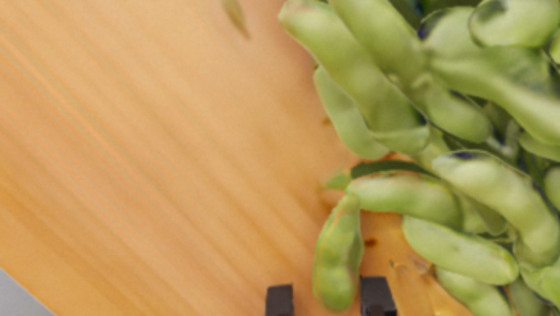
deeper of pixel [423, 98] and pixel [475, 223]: pixel [475, 223]
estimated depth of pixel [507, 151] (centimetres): 14.1
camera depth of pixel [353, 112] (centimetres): 14.3
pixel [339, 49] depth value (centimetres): 12.6
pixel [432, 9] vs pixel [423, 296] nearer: pixel [432, 9]
